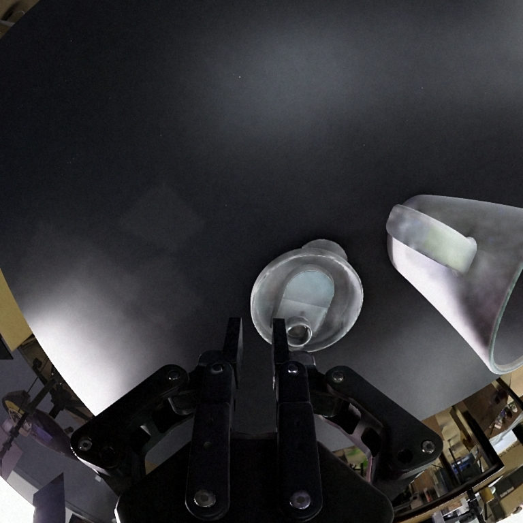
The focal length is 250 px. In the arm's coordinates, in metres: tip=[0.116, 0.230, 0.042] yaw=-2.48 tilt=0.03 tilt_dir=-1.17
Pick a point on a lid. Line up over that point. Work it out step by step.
Lid: pixel (324, 295)
Going straight down, the gripper lands at: (257, 292)
Gap right in the picture ≈ 0.052 m
Gap up in the picture ≈ -0.004 m
Picture right, in the arm's axes = (cos(yaw), sin(yaw)) = (cos(-2.48), sin(-2.48)) = (-0.789, -0.614)
Picture up, in the arm's axes = (-sin(yaw), cos(yaw)) = (0.614, -0.789)
Move = gap right · picture right + gap up · picture up = 0.052 · (-0.789, -0.614) + (-0.004) · (0.614, -0.789) = (-0.043, -0.029) m
Target = tip + move = (0.116, 0.230) + (-0.043, -0.029) = (0.073, 0.201) m
Distance to move = √((-0.043)² + (-0.029)²) = 0.052 m
Lined up to begin with (within 0.02 m)? 0.052 ≥ 0.02, so no
